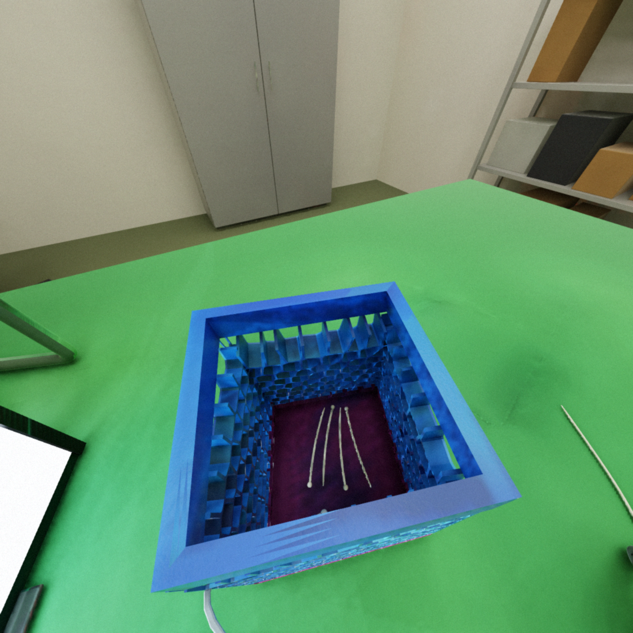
Give an estimate of the distance between the blue mesh basket @ (278,399) and the spot at (512,391). Give it in mm. -> about 260 mm
Range to the blue mesh basket @ (278,399) in mm? -> about 217 mm
Is the spot at (22,379) located more distant from the camera compared to the spot at (626,426)? Reply YES or NO. -> YES
distance from the spot at (383,242) to the spot at (22,379) in mm? -> about 581 mm
Need the closer of the spot at (35,417) and the spot at (469,323) to the camera. -> the spot at (35,417)
Find the depth of the spot at (193,608). Give it in mm. -> about 157 mm
Tell which is farther away: the spot at (383,242) or the spot at (512,391). -> the spot at (383,242)
